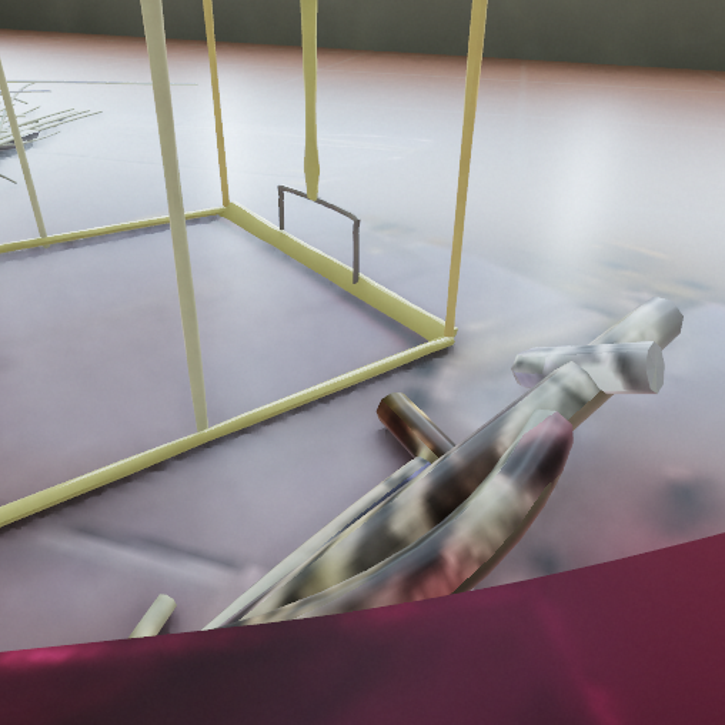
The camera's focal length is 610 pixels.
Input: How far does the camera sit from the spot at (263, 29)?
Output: The depth is 67.4 inches.
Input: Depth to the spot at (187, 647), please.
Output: The spot at (187, 647) sits about 3.7 inches away.
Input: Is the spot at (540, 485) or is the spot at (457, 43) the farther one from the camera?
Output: The farther one is the spot at (457, 43).
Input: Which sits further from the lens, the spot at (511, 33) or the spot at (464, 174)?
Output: the spot at (511, 33)
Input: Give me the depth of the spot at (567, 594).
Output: Roughly 4.6 inches.
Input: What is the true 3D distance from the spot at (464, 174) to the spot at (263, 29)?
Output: Around 68.1 inches.
